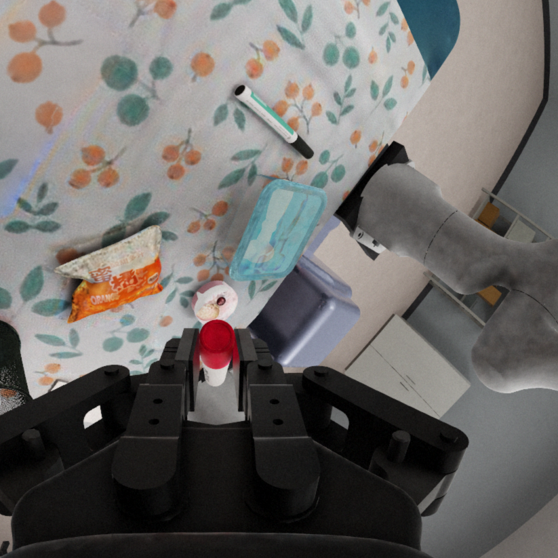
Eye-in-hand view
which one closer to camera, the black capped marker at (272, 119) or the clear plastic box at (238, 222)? The black capped marker
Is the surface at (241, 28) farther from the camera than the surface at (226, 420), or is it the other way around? The surface at (226, 420)
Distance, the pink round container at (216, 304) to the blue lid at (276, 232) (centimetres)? ~13.0 centimeters
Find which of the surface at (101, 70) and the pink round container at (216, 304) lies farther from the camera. The pink round container at (216, 304)
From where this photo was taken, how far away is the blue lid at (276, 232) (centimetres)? ~43.4 centimeters
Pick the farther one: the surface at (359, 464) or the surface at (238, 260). The surface at (238, 260)
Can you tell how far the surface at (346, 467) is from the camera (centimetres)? ~6.8 centimeters
